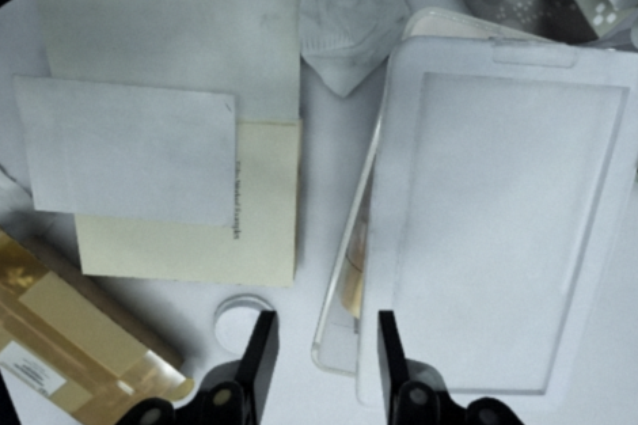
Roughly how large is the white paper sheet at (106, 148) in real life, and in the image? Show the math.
Actual span: about 21.5 cm
Opposite edges: (24, 142), (235, 159)
Span in pixels = sqrt((235 - 24)^2 + (159 - 142)^2) = 212 px
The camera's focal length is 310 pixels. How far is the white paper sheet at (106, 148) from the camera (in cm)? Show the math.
Distance = focal length * actual span / span in pixels = 310 * 21.5 / 212 = 31.4 cm
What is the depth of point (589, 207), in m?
0.256
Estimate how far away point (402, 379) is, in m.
0.102
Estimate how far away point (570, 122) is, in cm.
23.8
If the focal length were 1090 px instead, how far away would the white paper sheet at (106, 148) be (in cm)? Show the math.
Distance = focal length * actual span / span in pixels = 1090 * 21.5 / 212 = 110.5 cm
